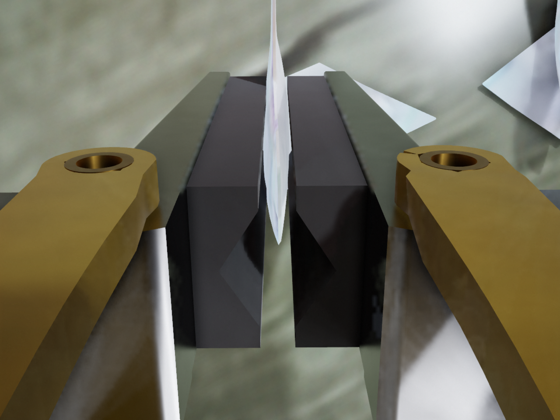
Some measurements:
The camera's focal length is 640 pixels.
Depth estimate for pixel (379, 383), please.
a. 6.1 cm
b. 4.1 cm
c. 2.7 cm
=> a. 6.1 cm
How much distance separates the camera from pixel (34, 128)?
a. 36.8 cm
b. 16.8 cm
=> b. 16.8 cm
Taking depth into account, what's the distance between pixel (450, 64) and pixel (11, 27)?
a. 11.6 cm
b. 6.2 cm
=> a. 11.6 cm
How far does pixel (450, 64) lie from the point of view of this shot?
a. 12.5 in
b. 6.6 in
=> b. 6.6 in
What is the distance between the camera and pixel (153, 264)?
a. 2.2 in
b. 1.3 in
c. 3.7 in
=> a. 2.2 in
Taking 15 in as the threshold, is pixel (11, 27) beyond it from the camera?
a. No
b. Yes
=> a. No
